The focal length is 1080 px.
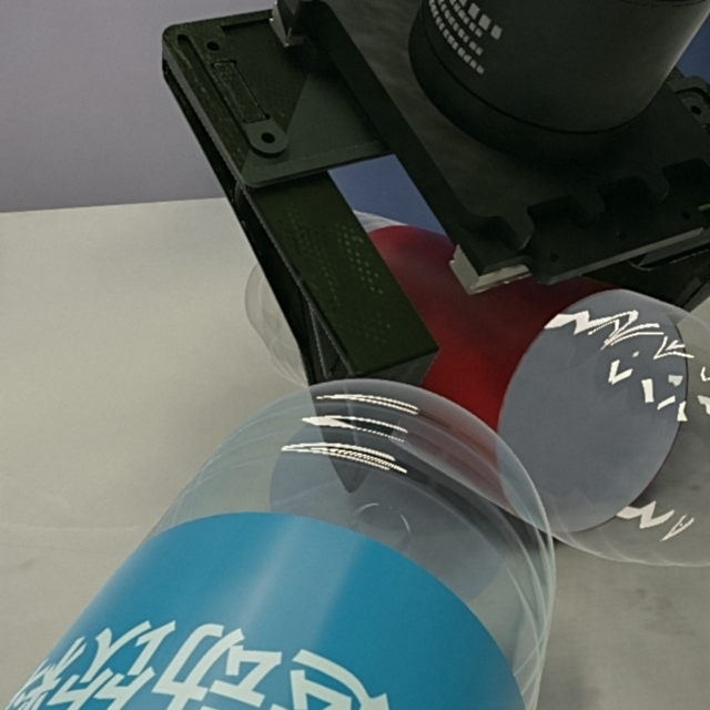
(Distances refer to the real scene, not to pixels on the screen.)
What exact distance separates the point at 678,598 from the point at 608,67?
122 millimetres

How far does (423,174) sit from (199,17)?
0.520m

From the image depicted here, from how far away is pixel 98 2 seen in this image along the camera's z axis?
71.7 cm

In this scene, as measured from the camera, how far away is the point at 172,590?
145mm

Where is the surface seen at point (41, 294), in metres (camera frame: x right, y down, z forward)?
(-0.156, -0.030, 0.539)

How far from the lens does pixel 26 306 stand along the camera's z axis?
523mm

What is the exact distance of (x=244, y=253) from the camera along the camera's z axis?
563 mm

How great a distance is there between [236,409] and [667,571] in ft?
0.559

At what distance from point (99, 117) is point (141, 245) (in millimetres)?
187

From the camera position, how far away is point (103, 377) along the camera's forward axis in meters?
0.425

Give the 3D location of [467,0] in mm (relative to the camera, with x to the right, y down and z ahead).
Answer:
(23, -72, 220)

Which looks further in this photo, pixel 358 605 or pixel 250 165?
pixel 250 165

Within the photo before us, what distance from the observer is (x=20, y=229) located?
2.212ft

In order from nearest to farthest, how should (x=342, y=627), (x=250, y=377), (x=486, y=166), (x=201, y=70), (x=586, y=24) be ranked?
(x=342, y=627)
(x=586, y=24)
(x=486, y=166)
(x=201, y=70)
(x=250, y=377)

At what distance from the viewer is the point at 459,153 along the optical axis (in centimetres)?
23.5

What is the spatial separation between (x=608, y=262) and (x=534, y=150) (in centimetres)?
3.0

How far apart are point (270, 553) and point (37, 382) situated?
30.1 cm

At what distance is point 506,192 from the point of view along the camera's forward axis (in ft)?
0.762

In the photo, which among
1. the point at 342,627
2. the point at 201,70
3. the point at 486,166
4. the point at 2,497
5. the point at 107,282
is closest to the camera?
the point at 342,627

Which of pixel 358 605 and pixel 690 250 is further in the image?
pixel 690 250

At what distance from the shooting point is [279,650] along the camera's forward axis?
0.133m

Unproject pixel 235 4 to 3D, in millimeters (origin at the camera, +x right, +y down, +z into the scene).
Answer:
(-77, -227, 702)

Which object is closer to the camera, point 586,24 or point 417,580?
point 417,580
